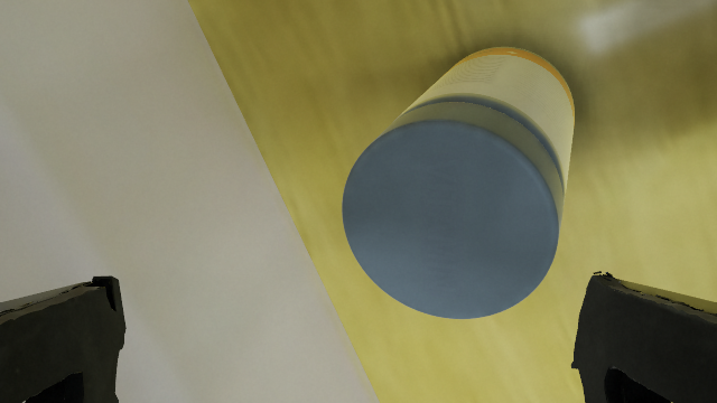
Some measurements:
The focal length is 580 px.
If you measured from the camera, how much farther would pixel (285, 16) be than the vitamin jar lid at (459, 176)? 10.5 cm
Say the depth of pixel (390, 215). 13.5 cm
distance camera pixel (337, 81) 23.3 cm
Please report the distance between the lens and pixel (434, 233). 13.3 cm
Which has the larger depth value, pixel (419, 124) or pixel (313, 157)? pixel (313, 157)
